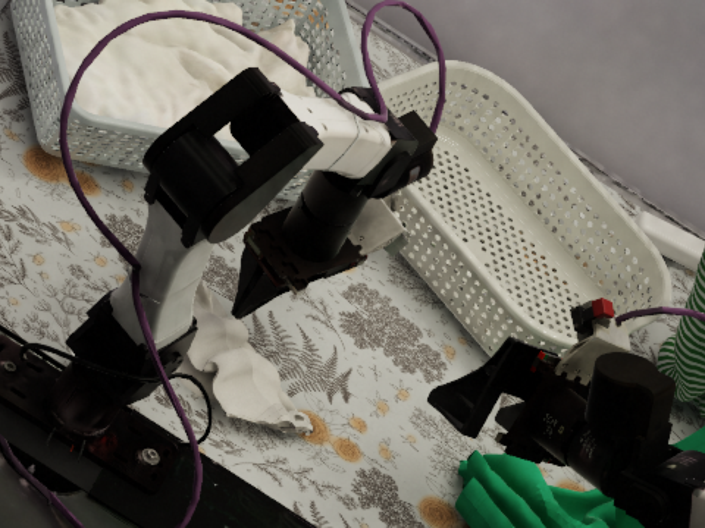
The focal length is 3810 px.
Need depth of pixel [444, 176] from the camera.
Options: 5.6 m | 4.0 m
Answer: 4.0 m
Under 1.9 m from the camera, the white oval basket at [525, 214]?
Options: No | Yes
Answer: No
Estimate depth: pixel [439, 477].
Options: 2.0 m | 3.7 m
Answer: 3.7 m
